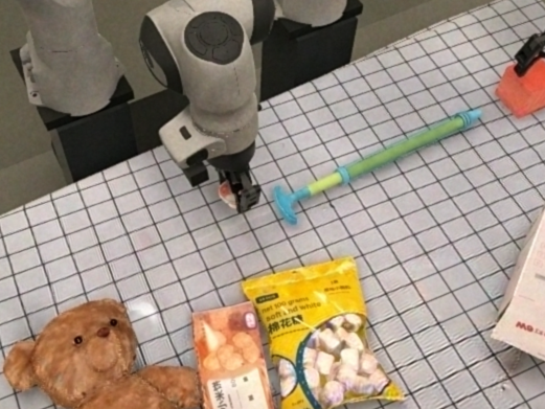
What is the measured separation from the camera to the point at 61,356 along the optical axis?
3.127 feet

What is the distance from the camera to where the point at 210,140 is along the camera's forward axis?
3.025ft

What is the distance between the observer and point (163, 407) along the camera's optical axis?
3.088ft

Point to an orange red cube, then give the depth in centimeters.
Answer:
(540,83), 129.9 centimeters

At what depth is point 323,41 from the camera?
1.48m

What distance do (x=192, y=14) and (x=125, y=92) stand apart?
0.49 m

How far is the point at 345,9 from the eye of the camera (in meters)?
1.46

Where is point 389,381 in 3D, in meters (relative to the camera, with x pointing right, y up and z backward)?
(0.163, -0.247, -1.006)

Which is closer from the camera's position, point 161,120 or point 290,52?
point 290,52

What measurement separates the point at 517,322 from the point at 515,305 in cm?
2.7

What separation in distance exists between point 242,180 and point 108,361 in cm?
30.8

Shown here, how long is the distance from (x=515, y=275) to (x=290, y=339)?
0.37 meters

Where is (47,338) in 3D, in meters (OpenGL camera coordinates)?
(-0.310, -0.184, -0.972)

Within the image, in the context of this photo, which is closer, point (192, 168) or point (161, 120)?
point (192, 168)

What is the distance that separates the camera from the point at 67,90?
1248 millimetres

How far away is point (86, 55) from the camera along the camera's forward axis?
121.0 cm

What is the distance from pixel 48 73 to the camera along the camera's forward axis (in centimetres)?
122.7

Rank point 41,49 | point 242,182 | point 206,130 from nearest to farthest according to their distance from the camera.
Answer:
point 206,130 < point 242,182 < point 41,49
